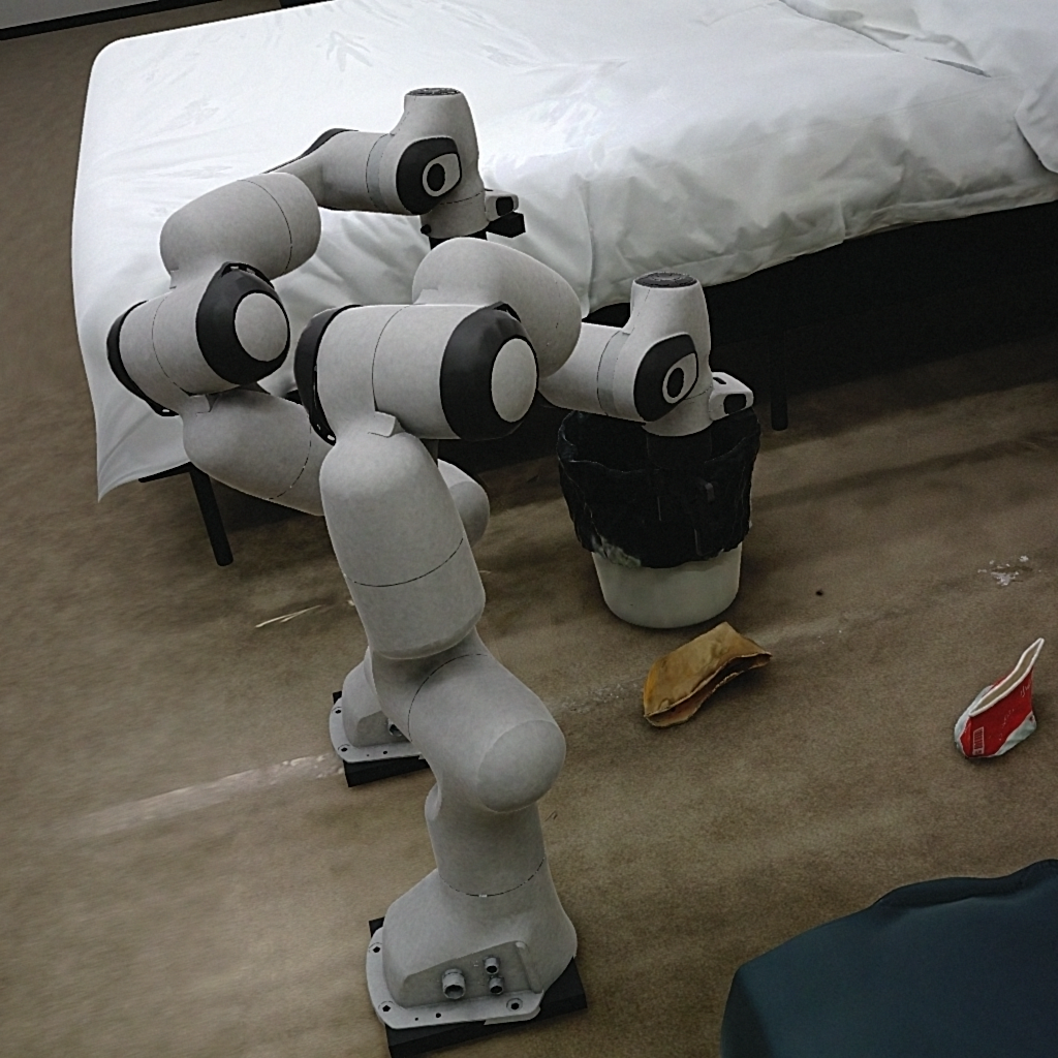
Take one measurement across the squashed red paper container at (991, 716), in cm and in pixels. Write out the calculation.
Actual size: about 7.3 cm
Edges: (992, 685), (1034, 730)
Size in pixels = sqrt((1034 - 992)^2 + (730 - 685)^2) = 62 px
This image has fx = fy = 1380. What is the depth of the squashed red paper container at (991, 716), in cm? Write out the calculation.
Depth = focal length * actual size / size in pixels = 1380 * 7.3 / 62 = 162.5 cm
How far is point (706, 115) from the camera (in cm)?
205.4
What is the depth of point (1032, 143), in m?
2.075
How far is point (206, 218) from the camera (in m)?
1.397
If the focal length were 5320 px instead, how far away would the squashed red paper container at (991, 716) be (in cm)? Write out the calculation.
Depth = focal length * actual size / size in pixels = 5320 * 7.3 / 62 = 626.4 cm
